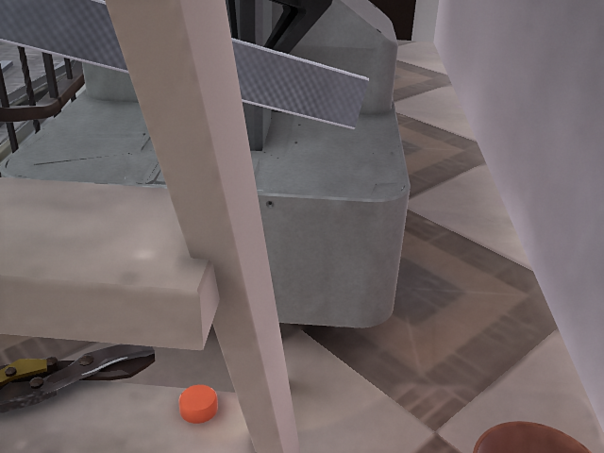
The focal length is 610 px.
Query: Which is nearer to the camera, would you say: pixel 377,222 or pixel 209,224?
Result: pixel 209,224
Query: camera to the tin snips at 114,361 distance pls
Measure in cm. Number only.
Result: 48.2
Query: Give the depth of the orange cap at 195,396 relative to the camera. Measure in cm. Number only.
Result: 45.2
Query: quick q: pixel 186,79 farther from cam than pixel 503,428?
Result: no
Query: What's the camera depth reading for pixel 305,227? Measure in cm. Number only.
Result: 71.7
